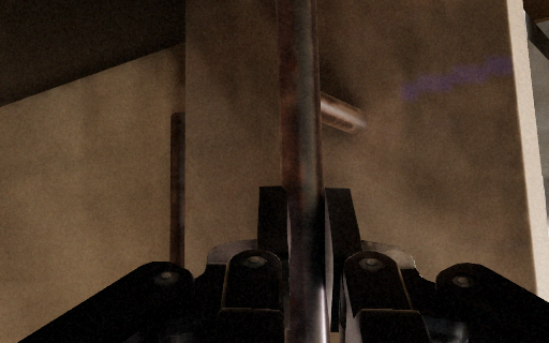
Does the spot at (318, 33) or the spot at (122, 25) sit farther from the camera?
the spot at (122, 25)
By how much does the camera's distance to the spot at (67, 270) exceed its distance to the spot at (529, 230)? No need to be exact. Don't use digits.
twenty-four centimetres
Which is the closer of the two, the spot at (458, 107) or the spot at (172, 49)?
the spot at (458, 107)
Determine the distance from the spot at (172, 49) to the spot at (26, 328). No need to be exact. Don't use digits.
twenty-one centimetres
If I'm looking through this camera, how far away is the spot at (26, 328)? No need to be exact. Don't use digits.
forty-three centimetres
Kindly provide the distance between the spot at (529, 230) and the spot at (67, 270). No need to be exact. Don't use digits.
thirty-two centimetres
